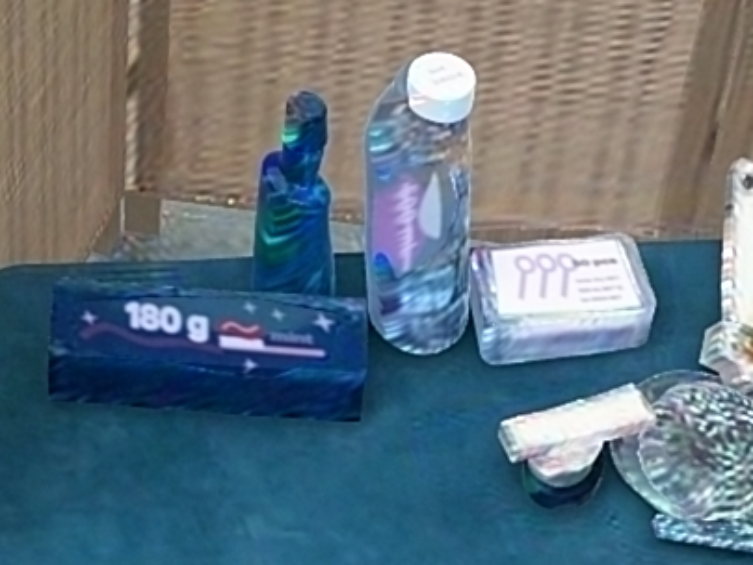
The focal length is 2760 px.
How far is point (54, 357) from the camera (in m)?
1.370
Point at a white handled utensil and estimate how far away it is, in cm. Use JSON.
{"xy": [748, 227], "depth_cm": 146.1}
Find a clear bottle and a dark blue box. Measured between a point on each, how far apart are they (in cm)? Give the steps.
Clear bottle: pixel (411, 179), depth ≈ 135.0 cm
Dark blue box: pixel (88, 363), depth ≈ 137.3 cm
Gap in the image plane ≈ 18.5 cm
Depth gap = 137.3 - 135.0 = 2.3 cm
Total distance = sqrt(gap in the image plane^2 + depth gap^2) = sqrt(18.5^2 + 2.3^2) = 18.6 cm
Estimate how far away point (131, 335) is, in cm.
138.0
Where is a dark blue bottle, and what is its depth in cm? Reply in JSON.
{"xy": [294, 197], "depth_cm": 138.0}
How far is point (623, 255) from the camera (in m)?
1.456
